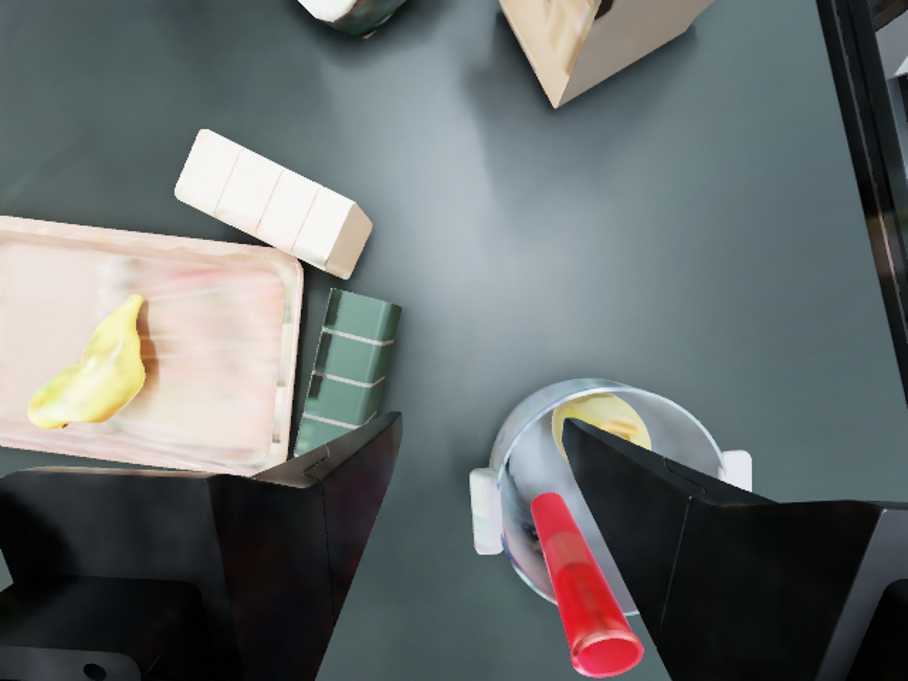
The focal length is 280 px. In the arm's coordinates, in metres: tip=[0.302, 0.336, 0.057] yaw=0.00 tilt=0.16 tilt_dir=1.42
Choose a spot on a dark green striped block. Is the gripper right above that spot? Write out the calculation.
Dark green striped block: at (353, 328)
Spot straight below the gripper: (470, 383)
Gap right in the image ≈ -0.066 m
Gap up in the image ≈ 0.036 m
Image right, in the arm's axes = (cos(yaw), sin(yaw)) = (cos(0.00), sin(0.00)) = (1.000, 0.000)
Image up, in the arm's axes = (-sin(yaw), cos(yaw)) = (0.000, 1.000)
Move = gap right × image right + gap up × image up = -0.066 × (1.000, 0.000) + 0.036 × (0.000, 1.000) = (-0.066, 0.036) m
Goal = tip + move = (0.302, 0.336) + (-0.066, 0.036) = (0.236, 0.372) m
Distance to move = √((-0.066)² + 0.036²) = 0.075 m
Lined up (within 0.02 m)? 0.075 ≥ 0.02, so no
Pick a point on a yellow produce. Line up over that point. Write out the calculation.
Yellow produce: at (56, 406)
Spot straight below the gripper: (470, 383)
Gap right in the image ≈ -0.229 m
Gap up in the image ≈ -0.011 m
Image right, in the arm's axes = (cos(yaw), sin(yaw)) = (cos(0.00), sin(0.00)) = (1.000, 0.000)
Image up, in the arm's axes = (-sin(yaw), cos(yaw)) = (0.000, 1.000)
Move = gap right × image right + gap up × image up = -0.229 × (1.000, 0.000) + (-0.011) × (0.000, 1.000) = (-0.229, -0.011) m
Goal = tip + move = (0.302, 0.336) + (-0.229, -0.011) = (0.073, 0.325) m
Distance to move = √((-0.229)² + (-0.011)²) = 0.229 m
Lined up already (within 0.02 m)? 0.229 ≥ 0.02, so no
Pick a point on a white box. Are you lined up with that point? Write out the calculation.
White box: at (312, 217)
Spot straight below the gripper: (470, 383)
Gap right in the image ≈ -0.089 m
Gap up in the image ≈ 0.095 m
Image right, in the arm's axes = (cos(yaw), sin(yaw)) = (cos(0.00), sin(0.00)) = (1.000, 0.000)
Image up, in the arm's axes = (-sin(yaw), cos(yaw)) = (0.000, 1.000)
Move = gap right × image right + gap up × image up = -0.089 × (1.000, 0.000) + 0.095 × (0.000, 1.000) = (-0.089, 0.095) m
Goal = tip + move = (0.302, 0.336) + (-0.089, 0.095) = (0.213, 0.431) m
Distance to move = √((-0.089)² + 0.095²) = 0.130 m
Lined up (within 0.02 m)? 0.130 ≥ 0.02, so no
